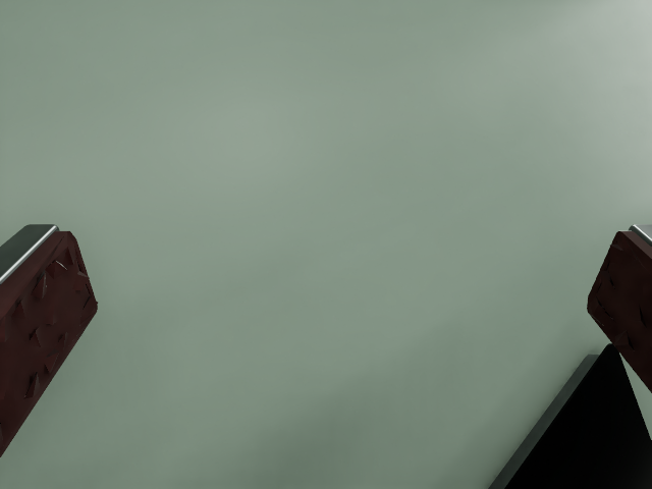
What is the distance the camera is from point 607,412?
0.648 feet

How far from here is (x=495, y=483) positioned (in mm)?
171

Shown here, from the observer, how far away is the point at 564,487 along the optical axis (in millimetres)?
177

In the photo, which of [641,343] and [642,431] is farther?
[642,431]

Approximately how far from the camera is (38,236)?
6.8cm

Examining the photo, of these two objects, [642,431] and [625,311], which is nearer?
[625,311]

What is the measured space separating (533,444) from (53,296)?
0.600 feet

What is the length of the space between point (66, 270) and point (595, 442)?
0.698 feet

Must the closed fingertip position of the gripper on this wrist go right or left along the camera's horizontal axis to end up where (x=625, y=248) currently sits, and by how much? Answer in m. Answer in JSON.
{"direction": "right", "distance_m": 0.044}

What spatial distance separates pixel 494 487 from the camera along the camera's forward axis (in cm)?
17.0

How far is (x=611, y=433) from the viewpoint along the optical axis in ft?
0.644

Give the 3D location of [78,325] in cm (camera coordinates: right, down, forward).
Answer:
(-4.1, 1.3, 7.3)

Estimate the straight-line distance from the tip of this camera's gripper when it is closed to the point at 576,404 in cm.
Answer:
16.5

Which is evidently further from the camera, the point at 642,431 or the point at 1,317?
the point at 642,431

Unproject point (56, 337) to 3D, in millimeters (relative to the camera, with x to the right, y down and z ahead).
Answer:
(-41, 14, 68)

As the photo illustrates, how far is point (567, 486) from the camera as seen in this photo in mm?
178

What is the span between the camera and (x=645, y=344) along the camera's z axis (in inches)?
2.55

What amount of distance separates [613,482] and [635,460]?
0.063 feet

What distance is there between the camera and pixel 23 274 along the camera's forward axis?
6.1 cm

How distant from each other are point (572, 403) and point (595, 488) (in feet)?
0.118

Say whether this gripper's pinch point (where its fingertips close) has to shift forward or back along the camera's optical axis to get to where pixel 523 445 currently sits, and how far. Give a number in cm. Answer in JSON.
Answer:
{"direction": "forward", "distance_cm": 10.6}

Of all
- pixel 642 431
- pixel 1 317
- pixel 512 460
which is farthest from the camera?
pixel 642 431

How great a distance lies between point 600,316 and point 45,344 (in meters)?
0.088

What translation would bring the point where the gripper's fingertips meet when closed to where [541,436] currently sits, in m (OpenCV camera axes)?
(0.085, 0.074, 0.105)

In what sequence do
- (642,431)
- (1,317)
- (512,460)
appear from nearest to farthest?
(1,317), (512,460), (642,431)

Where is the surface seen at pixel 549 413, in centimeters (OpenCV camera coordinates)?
(9.6, 7.2, 19.1)
